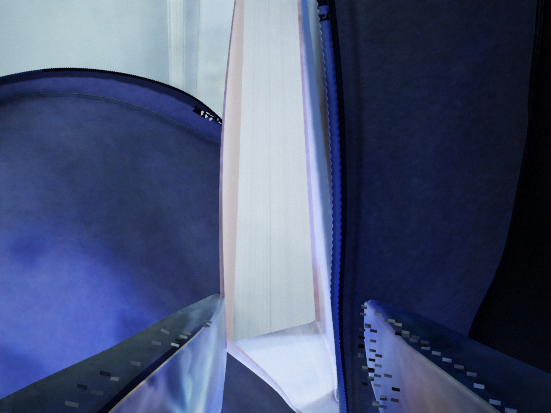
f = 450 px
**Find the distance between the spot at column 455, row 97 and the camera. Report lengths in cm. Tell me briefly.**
I'd estimate 10.6 cm.

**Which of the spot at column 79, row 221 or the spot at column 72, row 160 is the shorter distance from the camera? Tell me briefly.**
The spot at column 79, row 221 is nearer.

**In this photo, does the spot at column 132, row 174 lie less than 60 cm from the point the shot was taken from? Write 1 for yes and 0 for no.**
1

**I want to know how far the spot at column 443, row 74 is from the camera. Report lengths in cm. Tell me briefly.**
Roughly 10.6 cm from the viewpoint.

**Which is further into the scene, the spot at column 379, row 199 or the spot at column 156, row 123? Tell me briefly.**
The spot at column 156, row 123, by depth.

